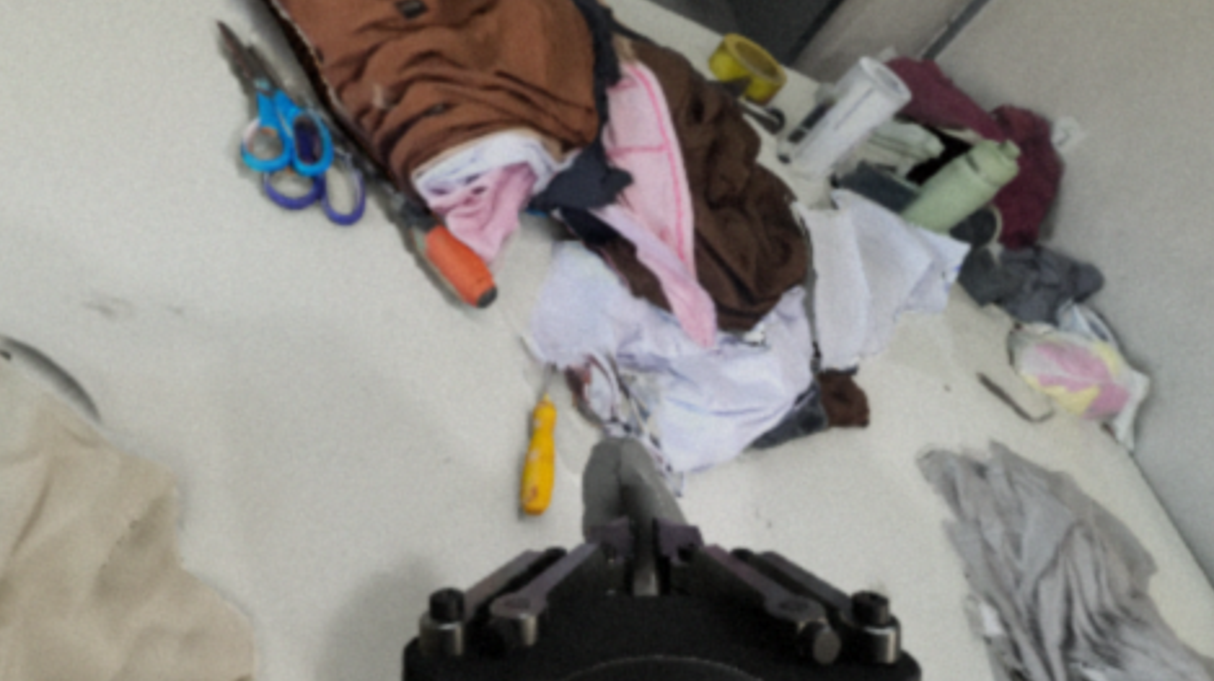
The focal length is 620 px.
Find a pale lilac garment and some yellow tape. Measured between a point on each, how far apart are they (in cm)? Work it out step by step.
Pale lilac garment: at (575, 332), depth ≈ 52.3 cm
Yellow tape: at (741, 63), depth ≈ 95.8 cm
Offset across the image ≈ 46.1 cm
Depth offset = 95.8 - 52.3 = 43.5 cm
Distance = sqrt(offset across the image^2 + depth offset^2) = sqrt(46.1^2 + 43.5^2) = 63.4 cm
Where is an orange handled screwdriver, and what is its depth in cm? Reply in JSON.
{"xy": [467, 286], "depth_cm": 48.0}
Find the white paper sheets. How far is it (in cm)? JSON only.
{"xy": [876, 267], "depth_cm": 83.9}
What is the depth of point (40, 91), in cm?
42.5
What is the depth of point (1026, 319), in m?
1.02
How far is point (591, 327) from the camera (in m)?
0.53
